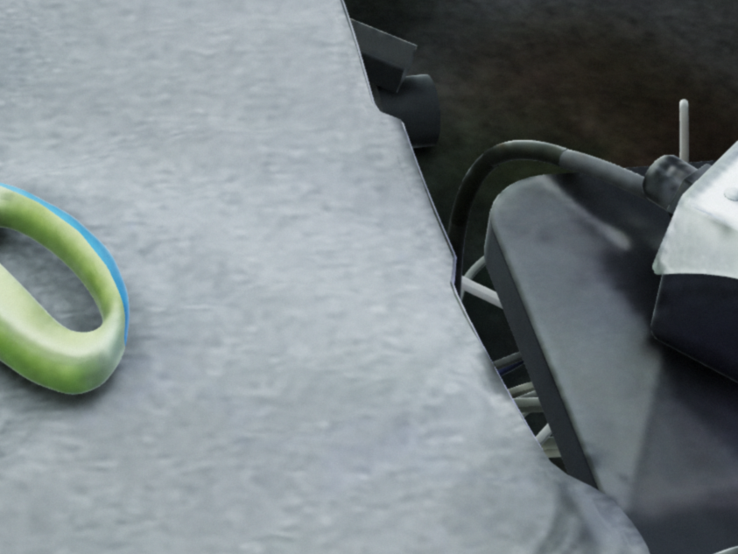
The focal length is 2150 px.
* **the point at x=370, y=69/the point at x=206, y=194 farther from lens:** The point at x=370, y=69
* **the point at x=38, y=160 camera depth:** 619 mm
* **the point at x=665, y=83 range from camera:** 1892 mm
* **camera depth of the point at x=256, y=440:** 542 mm
